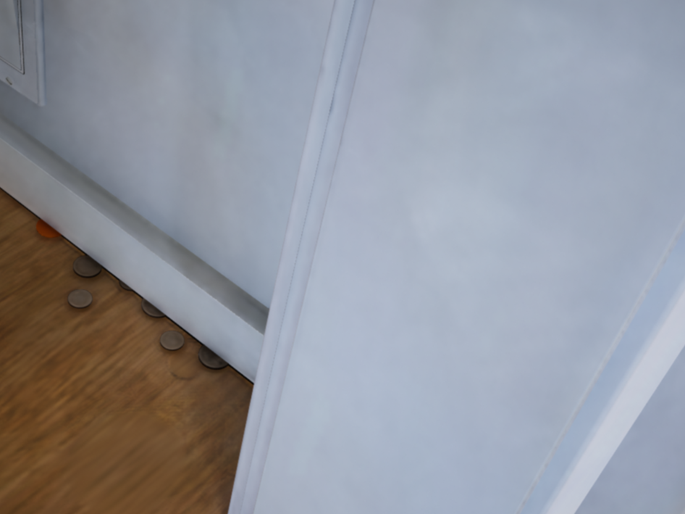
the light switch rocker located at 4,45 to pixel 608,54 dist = 55.1 centimetres.
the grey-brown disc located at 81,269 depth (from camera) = 81.5 centimetres.
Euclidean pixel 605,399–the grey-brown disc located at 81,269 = 49.6 centimetres.
